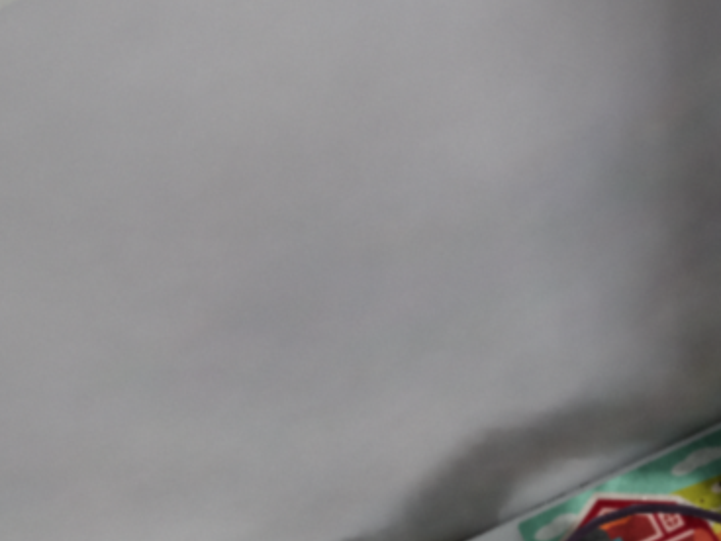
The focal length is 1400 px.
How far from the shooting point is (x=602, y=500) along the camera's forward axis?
119.8cm

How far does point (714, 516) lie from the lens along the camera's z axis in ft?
3.049

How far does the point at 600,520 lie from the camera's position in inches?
38.46

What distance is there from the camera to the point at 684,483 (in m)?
1.191

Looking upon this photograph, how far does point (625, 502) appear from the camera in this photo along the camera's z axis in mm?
1193
